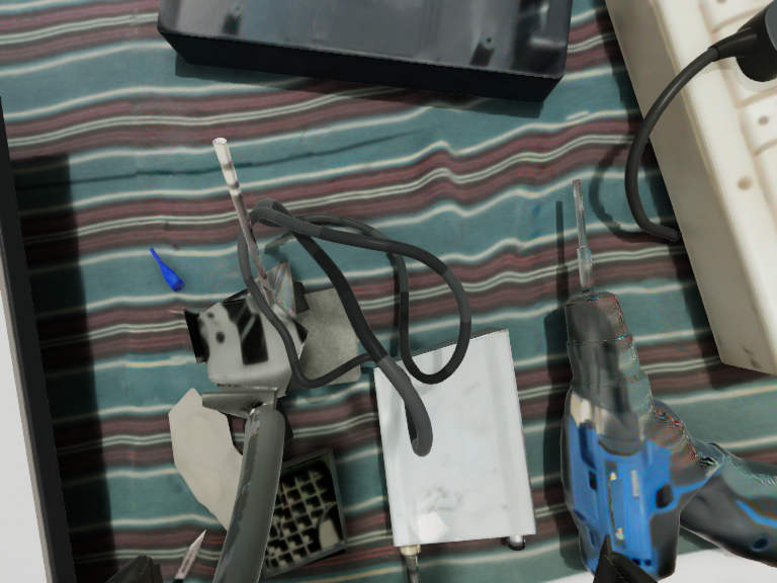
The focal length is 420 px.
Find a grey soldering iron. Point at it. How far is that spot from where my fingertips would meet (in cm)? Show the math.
Where the fingertips would meet: at (379, 575), depth ≈ 8.8 cm
Grey soldering iron: at (256, 477), depth ≈ 17.1 cm
Ahead = object depth - fingertip depth = 17.1 - 8.8 = 8.3 cm
Right of the fingertips ≈ -5.3 cm
Down from the fingertips ≈ 1.6 cm
Distance = sqrt(ahead^2 + right^2 + down^2) = sqrt(8.3^2 + (-5.3)^2 + 1.6^2) = 10.0 cm
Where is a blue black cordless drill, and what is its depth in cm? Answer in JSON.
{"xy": [612, 420], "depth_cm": 21.8}
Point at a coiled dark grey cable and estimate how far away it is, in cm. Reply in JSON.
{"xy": [417, 413], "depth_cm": 13.3}
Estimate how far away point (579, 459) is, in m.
0.225
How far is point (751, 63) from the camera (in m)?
0.213
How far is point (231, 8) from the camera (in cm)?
24.8
